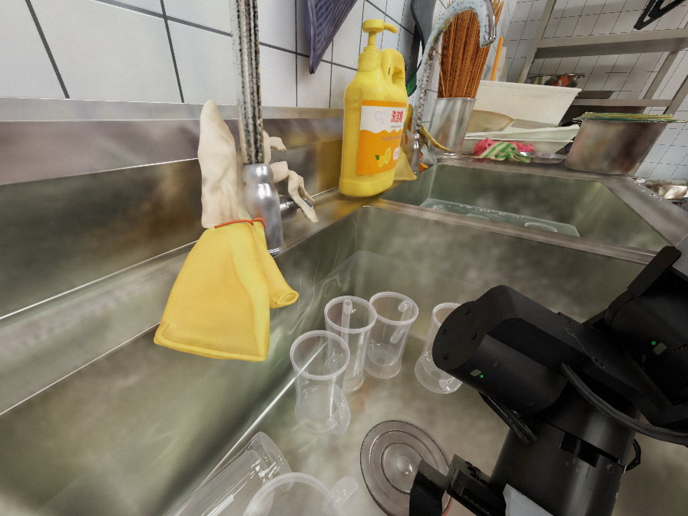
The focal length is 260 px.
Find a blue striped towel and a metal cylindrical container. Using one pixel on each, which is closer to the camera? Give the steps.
Blue striped towel: at (322, 31), depth ≈ 37.9 cm
Metal cylindrical container: at (592, 139), depth ≈ 70.2 cm
Compare the depths: 37.9 < 70.2
Closer to the camera: blue striped towel
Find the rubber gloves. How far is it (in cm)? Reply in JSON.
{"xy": [230, 303], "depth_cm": 21.9}
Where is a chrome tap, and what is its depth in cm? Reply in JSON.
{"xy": [263, 199], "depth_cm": 26.8}
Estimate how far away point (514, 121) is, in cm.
93.8
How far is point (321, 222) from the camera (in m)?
0.392
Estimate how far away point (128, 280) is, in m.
0.241
